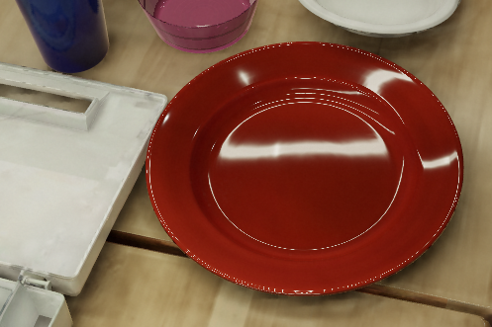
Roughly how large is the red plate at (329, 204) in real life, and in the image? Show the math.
True size ≈ 25.9 cm
Edges: (145, 168), (464, 168)
Size in the image = 464 - 145 = 319 px
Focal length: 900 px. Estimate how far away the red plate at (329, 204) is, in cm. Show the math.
Distance from the camera = focal length × true size / size in the image = 900 × 25.9 / 319 = 73.1 cm
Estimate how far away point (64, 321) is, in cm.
66.1
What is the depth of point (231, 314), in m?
0.683
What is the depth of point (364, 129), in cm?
77.9
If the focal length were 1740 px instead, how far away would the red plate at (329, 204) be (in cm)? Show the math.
Distance from the camera = focal length × true size / size in the image = 1740 × 25.9 / 319 = 141.3 cm
